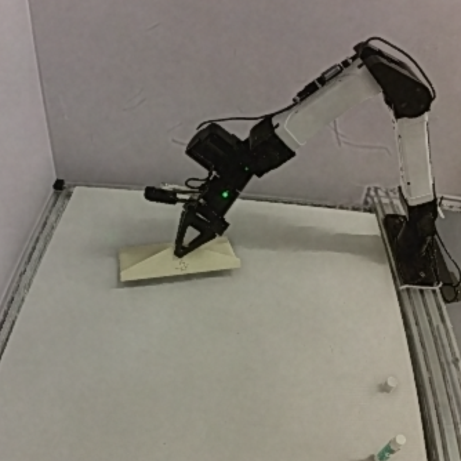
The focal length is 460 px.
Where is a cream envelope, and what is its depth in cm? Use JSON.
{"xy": [162, 254], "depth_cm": 80.7}
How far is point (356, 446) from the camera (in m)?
0.618
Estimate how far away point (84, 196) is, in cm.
101.7
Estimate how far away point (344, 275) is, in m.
0.864
